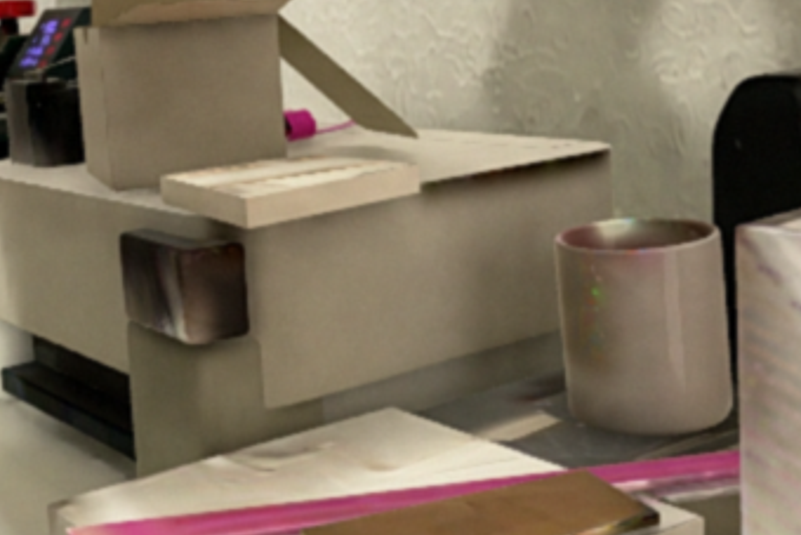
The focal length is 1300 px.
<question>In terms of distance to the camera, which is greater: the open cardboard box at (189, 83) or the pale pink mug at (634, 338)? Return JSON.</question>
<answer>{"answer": "open cardboard box"}</answer>
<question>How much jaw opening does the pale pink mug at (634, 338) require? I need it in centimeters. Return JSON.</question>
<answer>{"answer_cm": 8.0}</answer>
